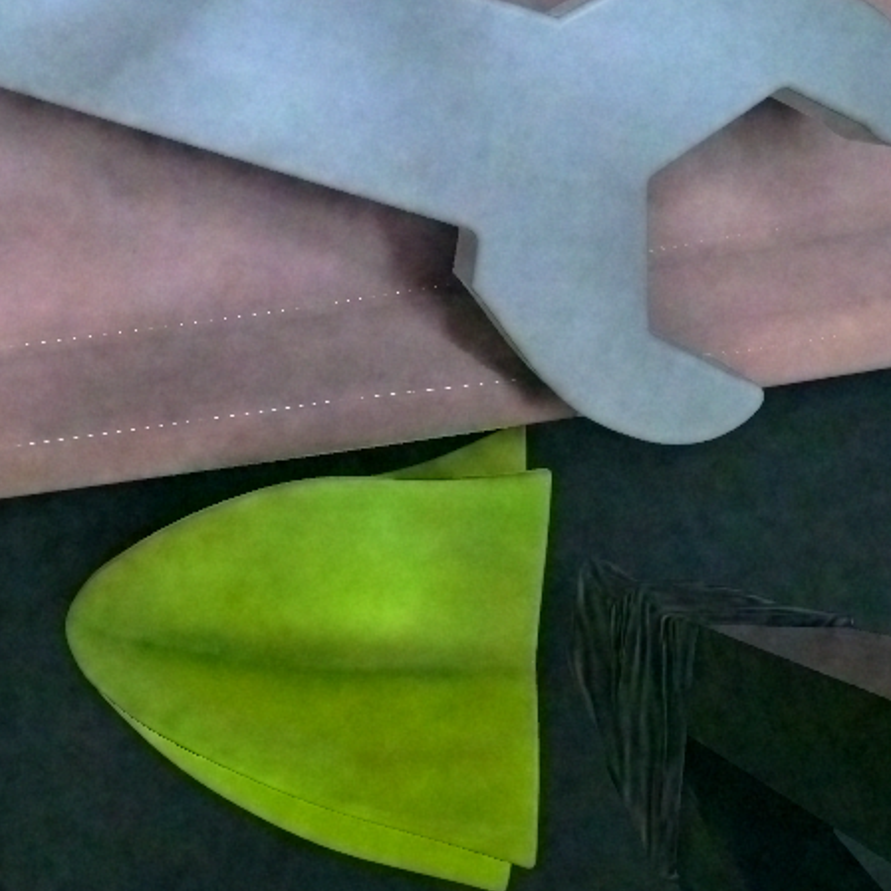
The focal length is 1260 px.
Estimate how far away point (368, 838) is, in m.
0.13
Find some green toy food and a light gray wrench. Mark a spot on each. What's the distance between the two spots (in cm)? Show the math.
Green toy food: at (314, 707), depth ≈ 11.5 cm
Light gray wrench: at (54, 6), depth ≈ 10.5 cm
Gap in the image plane ≈ 6.5 cm
Depth gap = 11.5 − 10.5 = 1.0 cm
Straight-line distance = √(gap in the image plane² + depth gap²) = √(6.5² + 1.0²) = 6.6 cm
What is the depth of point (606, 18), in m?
0.11
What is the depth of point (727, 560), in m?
0.15
